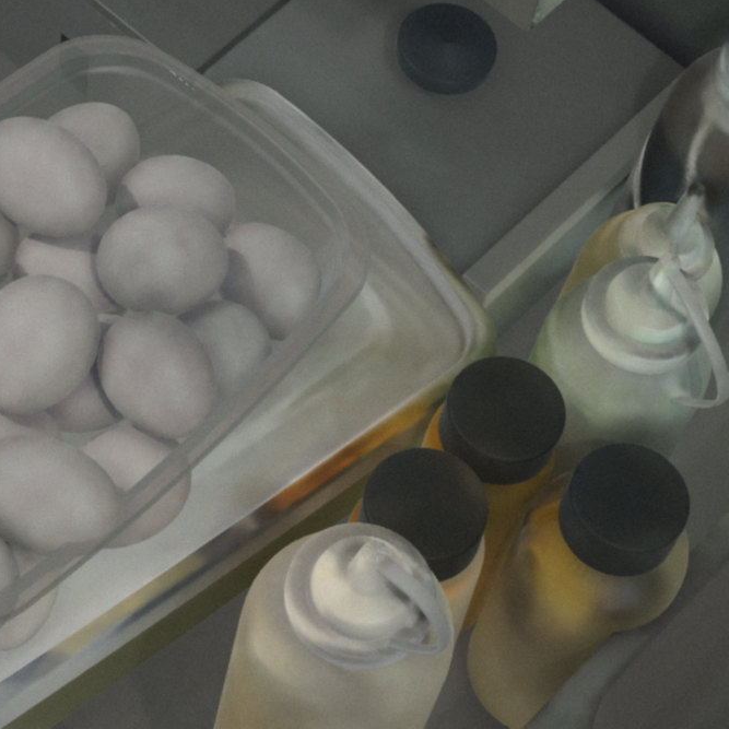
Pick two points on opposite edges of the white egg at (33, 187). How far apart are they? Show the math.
Real span ≈ 4.2 cm
Edge pixels: (12, 220), (70, 132)
Span in pixels = √((70 − 12)² + (220 − 132)²) = 105 px
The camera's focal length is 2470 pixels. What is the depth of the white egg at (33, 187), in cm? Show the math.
Distance from the camera = focal length × real span ÷ span in pixels = 2470 × 4.2 ÷ 105 = 98.8 cm
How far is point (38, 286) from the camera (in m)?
0.924
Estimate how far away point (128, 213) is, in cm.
96.6
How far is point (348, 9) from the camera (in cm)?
113.6
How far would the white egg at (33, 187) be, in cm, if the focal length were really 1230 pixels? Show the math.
Distance from the camera = focal length × real span ÷ span in pixels = 1230 × 4.2 ÷ 105 = 49.2 cm
